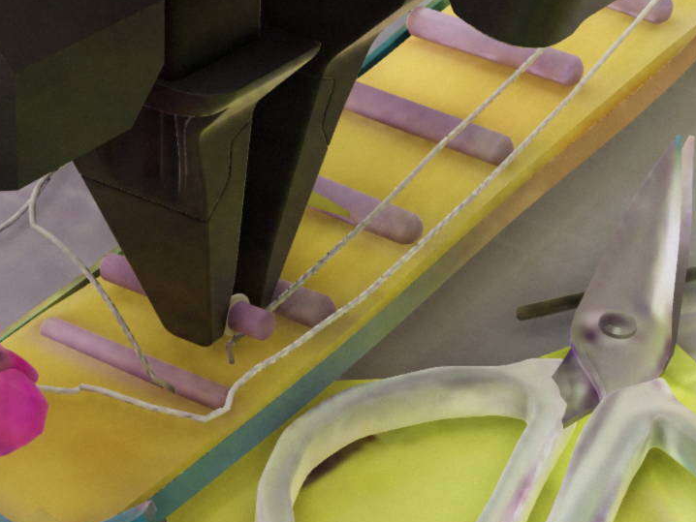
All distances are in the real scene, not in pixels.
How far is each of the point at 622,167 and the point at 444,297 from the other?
2.59 inches

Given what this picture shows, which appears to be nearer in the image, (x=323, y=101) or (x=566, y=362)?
(x=323, y=101)

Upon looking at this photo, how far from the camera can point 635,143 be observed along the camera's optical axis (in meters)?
0.603

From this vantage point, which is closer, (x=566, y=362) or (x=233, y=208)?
(x=233, y=208)

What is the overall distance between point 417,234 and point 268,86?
8.9 cm

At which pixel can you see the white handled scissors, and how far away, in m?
(616, 297), 0.525 m

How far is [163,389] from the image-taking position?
1.596ft

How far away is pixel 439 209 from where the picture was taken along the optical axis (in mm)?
531

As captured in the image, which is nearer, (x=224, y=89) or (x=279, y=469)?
(x=224, y=89)

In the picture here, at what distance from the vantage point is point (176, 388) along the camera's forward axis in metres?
0.485

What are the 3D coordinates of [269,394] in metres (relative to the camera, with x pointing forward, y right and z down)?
(0.485, -0.014, 0.024)

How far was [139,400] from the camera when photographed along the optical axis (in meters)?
0.478

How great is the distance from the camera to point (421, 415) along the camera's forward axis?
19.70 inches

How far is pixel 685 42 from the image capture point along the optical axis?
22.94 inches

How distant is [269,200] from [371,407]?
4.2 centimetres

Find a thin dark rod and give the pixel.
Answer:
(535, 309)

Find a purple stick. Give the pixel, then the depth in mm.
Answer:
(262, 323), 486 mm

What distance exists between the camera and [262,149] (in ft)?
1.590

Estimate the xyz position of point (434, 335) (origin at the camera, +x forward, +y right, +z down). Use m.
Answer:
(0.541, 0.017, 0.015)

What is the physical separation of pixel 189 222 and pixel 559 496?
80 millimetres
